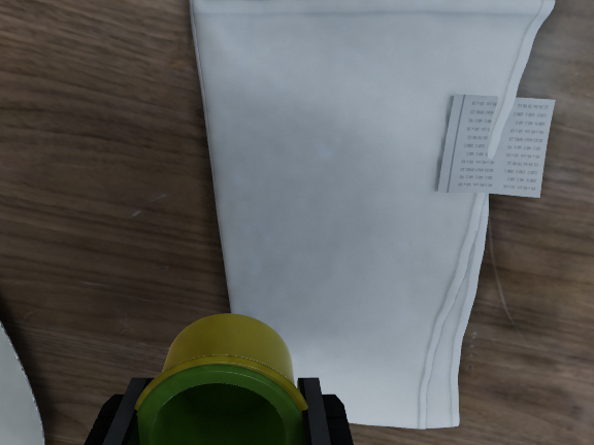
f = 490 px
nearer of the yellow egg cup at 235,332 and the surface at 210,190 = The yellow egg cup at 235,332
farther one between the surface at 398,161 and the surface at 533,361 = The surface at 533,361
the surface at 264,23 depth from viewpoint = 0.23 m
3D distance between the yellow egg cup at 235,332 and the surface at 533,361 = 0.23 m
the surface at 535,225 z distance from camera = 0.28 m
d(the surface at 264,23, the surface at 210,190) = 0.09 m
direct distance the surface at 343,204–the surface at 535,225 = 0.11 m
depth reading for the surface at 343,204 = 0.26 m
